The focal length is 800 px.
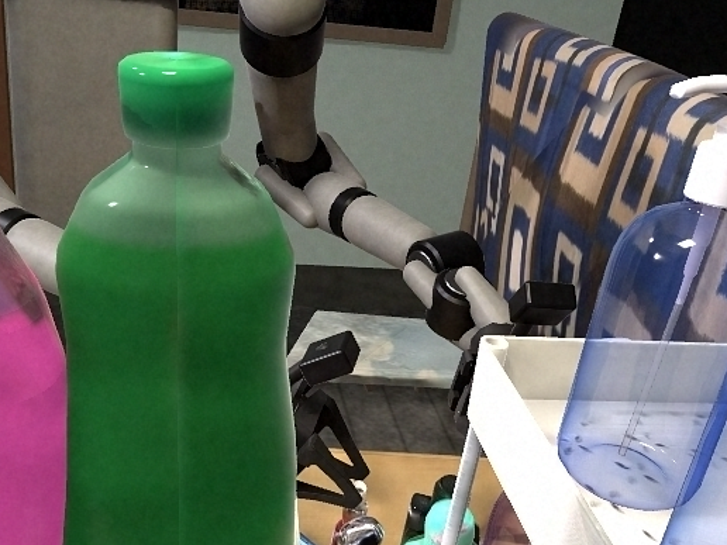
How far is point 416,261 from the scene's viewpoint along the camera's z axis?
80.0 cm

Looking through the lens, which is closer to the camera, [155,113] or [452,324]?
[155,113]

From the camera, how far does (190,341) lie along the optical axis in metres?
0.24

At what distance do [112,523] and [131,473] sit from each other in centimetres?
2.2

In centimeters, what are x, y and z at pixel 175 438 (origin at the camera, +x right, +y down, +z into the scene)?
(-6.0, 5.3, 24.7)

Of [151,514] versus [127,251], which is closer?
[127,251]

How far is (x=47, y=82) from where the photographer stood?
31.82 inches

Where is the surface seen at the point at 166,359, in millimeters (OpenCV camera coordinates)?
(-60, 27, 238)

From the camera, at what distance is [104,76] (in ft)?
2.68

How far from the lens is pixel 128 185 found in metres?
0.23

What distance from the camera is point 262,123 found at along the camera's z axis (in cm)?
92.2

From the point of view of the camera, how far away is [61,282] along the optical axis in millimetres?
239

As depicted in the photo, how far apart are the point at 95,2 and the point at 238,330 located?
65.7cm

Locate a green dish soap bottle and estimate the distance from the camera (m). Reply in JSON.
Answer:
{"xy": [212, 503], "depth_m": 0.258}

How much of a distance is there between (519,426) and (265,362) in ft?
0.63

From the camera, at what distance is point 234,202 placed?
236 mm

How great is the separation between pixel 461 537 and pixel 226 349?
1.206ft
